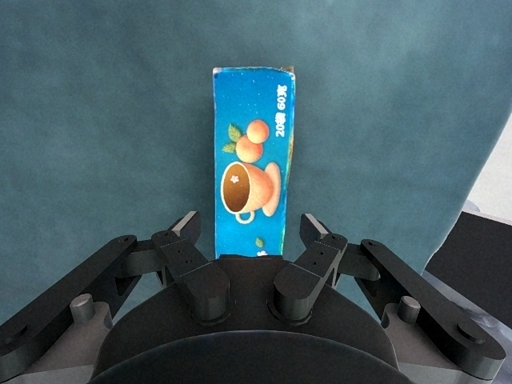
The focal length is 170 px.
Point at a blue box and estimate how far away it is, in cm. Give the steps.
Pixel: (256, 98)
Opposite edges: (214, 162), (291, 161)
Span in the image = √((291 - 214)² + (162 - 161)²) = 77 px
Real span ≈ 5.1 cm
Depth = focal length × real span / span in the image = 170 × 5.1 / 77 = 11.3 cm
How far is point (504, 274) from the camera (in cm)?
25.6
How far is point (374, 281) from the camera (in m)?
0.093
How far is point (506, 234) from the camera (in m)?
0.262
